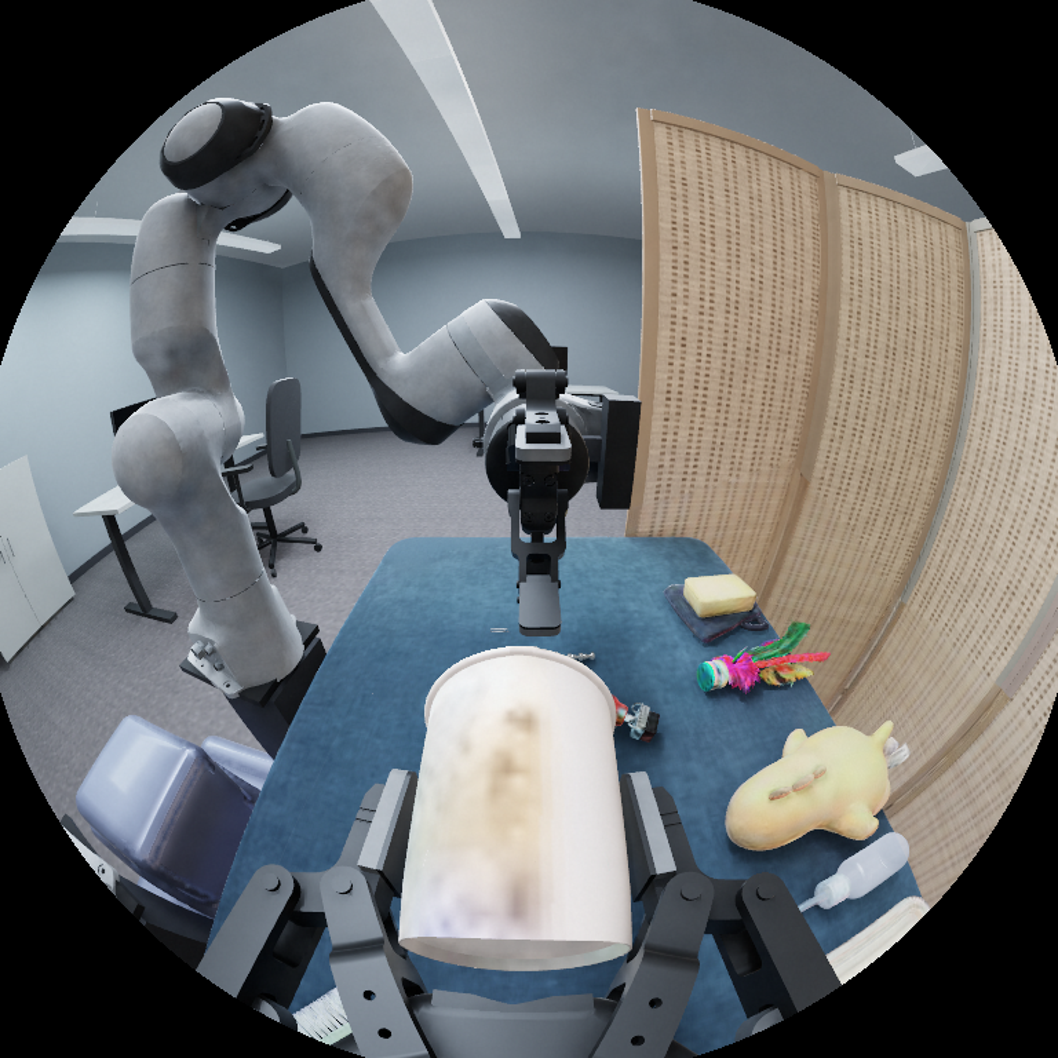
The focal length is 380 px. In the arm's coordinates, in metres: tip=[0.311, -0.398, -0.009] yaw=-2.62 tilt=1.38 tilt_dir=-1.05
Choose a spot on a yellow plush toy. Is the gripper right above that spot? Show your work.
Yellow plush toy: pixel (827, 795)
Spot straight below the gripper: (520, 825)
Offset right in the image ≈ 0.276 m
Offset up in the image ≈ 0.028 m
Image right, in the arm's axes = (cos(yaw), sin(yaw)) = (cos(-2.62), sin(-2.62)) = (-0.867, -0.498)
Image up, in the arm's axes = (-sin(yaw), cos(yaw)) = (0.498, -0.867)
Move = offset right × image right + offset up × image up = 0.276 × (-0.867, -0.498) + 0.028 × (0.498, -0.867) = (-0.225, -0.162) m
New position = tip + move = (0.311, -0.398) + (-0.225, -0.162) = (0.086, -0.560) m
Length of the move = √((-0.225)² + (-0.162)²) = 0.277 m
Lined up (within 0.02 m)? 0.277 ≥ 0.02, so no
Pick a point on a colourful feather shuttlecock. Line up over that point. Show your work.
Colourful feather shuttlecock: pixel (737, 668)
Spot straight below the gripper: (520, 825)
Offset right in the image ≈ 0.280 m
Offset up in the image ≈ 0.251 m
Image right, in the arm's axes = (cos(yaw), sin(yaw)) = (cos(-2.62), sin(-2.62)) = (-0.867, -0.498)
Image up, in the arm's axes = (-sin(yaw), cos(yaw)) = (0.498, -0.867)
Move = offset right × image right + offset up × image up = 0.280 × (-0.867, -0.498) + 0.251 × (0.498, -0.867) = (-0.118, -0.357) m
New position = tip + move = (0.311, -0.398) + (-0.118, -0.357) = (0.193, -0.755) m
Length of the move = √((-0.118)² + (-0.357)²) = 0.376 m
Lined up before the move (within 0.02 m)? 0.376 ≥ 0.02, so no
